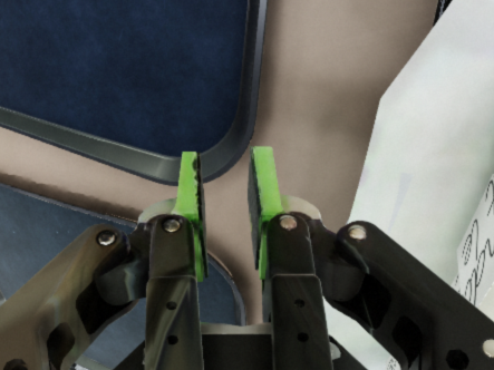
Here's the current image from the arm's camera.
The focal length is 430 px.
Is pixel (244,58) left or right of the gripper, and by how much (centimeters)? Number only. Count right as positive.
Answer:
0.8
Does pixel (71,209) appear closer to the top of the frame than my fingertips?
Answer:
No
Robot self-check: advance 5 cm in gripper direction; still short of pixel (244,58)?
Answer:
Yes
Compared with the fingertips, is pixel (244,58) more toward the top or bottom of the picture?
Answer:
Top
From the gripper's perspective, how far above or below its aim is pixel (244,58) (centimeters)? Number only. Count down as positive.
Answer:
-1.9
